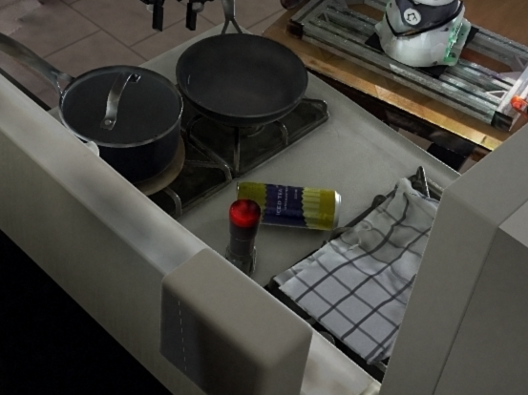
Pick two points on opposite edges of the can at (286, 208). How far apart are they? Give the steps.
Actual span ≈ 5.6 cm
Opposite edges: (285, 225), (289, 186)
Span in pixels = √((289 - 285)² + (225 - 186)²) = 39 px
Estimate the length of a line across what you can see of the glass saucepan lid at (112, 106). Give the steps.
Actual span ≈ 16.8 cm
Opposite edges: (58, 106), (183, 106)
Span in pixels = 183 - 58 = 125 px
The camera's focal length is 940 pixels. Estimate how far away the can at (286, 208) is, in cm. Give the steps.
Distance from the camera = focal length × actual span / span in pixels = 940 × 5.6 / 39 = 135.0 cm
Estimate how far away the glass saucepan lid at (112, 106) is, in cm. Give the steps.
Distance from the camera = focal length × actual span / span in pixels = 940 × 16.8 / 125 = 126.3 cm
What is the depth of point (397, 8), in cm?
186.6
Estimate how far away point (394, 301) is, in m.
1.223
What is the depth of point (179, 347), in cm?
59.6
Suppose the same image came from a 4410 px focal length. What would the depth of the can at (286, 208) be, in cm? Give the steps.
Distance from the camera = focal length × actual span / span in pixels = 4410 × 5.6 / 39 = 633.2 cm
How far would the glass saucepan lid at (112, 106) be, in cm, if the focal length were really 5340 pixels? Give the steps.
Distance from the camera = focal length × actual span / span in pixels = 5340 × 16.8 / 125 = 717.7 cm
